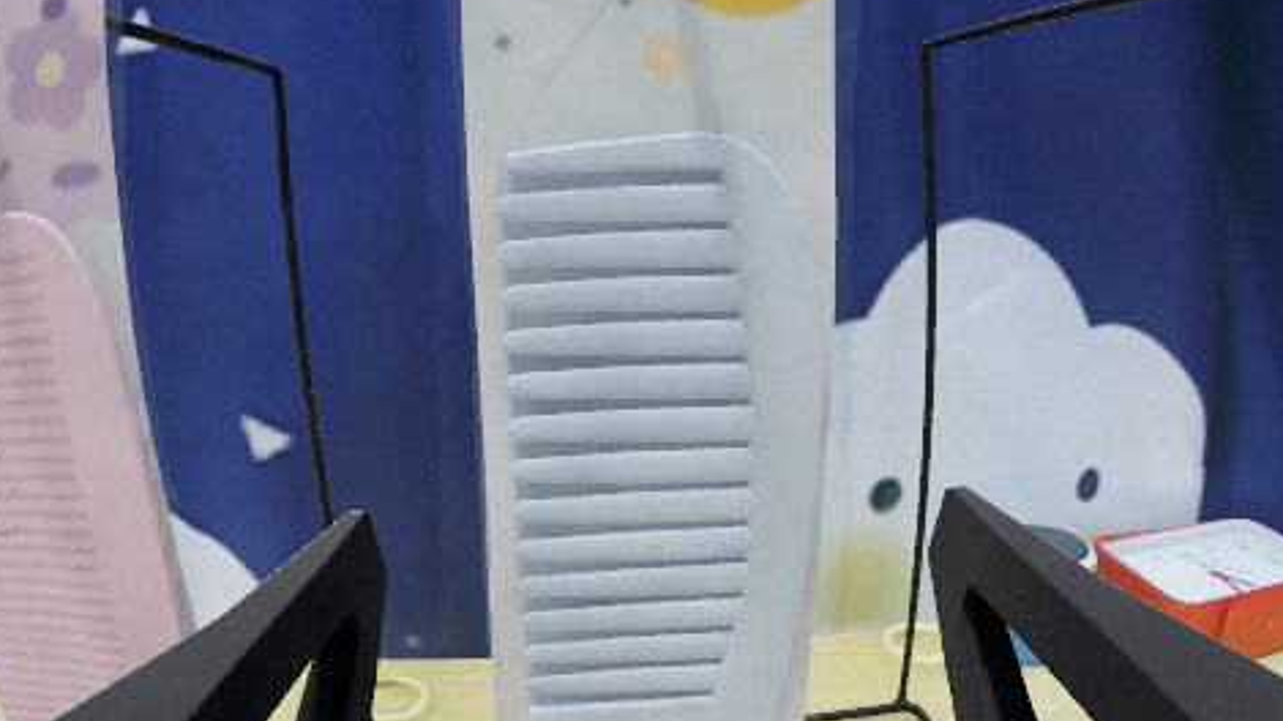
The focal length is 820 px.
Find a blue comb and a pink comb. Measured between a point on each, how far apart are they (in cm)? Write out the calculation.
Blue comb: pixel (705, 566), depth ≈ 13.8 cm
Pink comb: pixel (36, 544), depth ≈ 11.9 cm
Offset in the image plane ≈ 11.7 cm
Depth offset = 13.8 − 11.9 = 1.9 cm
Distance = √(offset in the image plane² + depth offset²) = √(11.7² + 1.9²) = 11.9 cm
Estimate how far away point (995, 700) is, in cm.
9.3
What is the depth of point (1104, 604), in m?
0.071
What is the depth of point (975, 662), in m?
0.096
